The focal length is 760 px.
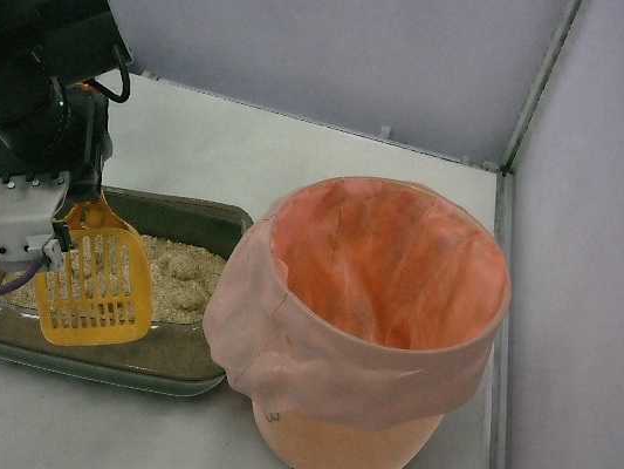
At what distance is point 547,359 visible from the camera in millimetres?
866

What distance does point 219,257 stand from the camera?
1.011 meters

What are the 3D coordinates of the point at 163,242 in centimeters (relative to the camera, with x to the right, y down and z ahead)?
(-19.8, 1.0, 100.8)

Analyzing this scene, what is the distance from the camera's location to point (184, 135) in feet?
4.025

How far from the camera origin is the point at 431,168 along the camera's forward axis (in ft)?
4.211

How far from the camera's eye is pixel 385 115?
4.509ft

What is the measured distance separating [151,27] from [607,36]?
2.571 ft

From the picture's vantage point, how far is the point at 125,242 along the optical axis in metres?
0.679

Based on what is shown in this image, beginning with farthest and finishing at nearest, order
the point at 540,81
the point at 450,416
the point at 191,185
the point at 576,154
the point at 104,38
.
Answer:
the point at 540,81
the point at 191,185
the point at 576,154
the point at 450,416
the point at 104,38

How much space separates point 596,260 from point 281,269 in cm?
34.1

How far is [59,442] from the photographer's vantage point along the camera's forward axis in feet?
2.584

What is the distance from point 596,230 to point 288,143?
58.2cm

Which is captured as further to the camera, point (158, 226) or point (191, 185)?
point (191, 185)

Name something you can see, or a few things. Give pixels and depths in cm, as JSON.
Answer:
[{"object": "yellow litter scoop", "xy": [138, 269], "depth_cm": 67.8}, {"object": "pink container", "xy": [470, 270], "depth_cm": 76.5}]

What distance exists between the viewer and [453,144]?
138.1cm

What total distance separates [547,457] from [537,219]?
0.413 metres

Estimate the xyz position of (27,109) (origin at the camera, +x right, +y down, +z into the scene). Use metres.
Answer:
(-0.206, -0.090, 0.548)

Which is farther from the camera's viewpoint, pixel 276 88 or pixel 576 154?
pixel 276 88
